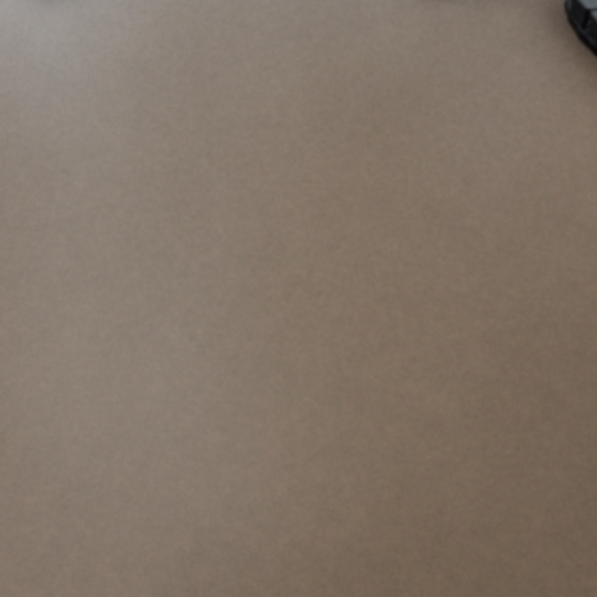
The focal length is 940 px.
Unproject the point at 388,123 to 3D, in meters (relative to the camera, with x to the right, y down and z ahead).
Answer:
(0.040, -0.079, 0.424)

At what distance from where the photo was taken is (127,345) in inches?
12.46

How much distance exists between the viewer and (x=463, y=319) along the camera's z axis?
0.329 metres

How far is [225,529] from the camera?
10.39 inches

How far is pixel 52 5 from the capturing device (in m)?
0.512

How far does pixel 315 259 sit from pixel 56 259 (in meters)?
0.096

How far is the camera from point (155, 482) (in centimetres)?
27.5

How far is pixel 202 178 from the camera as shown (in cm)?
39.0

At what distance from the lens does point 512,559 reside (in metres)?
0.259

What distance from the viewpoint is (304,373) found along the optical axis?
30.8 cm

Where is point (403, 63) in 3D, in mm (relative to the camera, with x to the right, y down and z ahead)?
(52, -117, 467)

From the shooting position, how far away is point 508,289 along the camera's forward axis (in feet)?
1.117

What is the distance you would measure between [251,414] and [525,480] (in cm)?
8.4

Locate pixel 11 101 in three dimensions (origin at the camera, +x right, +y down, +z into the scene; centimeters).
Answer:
(-13.4, -9.2, 43.5)
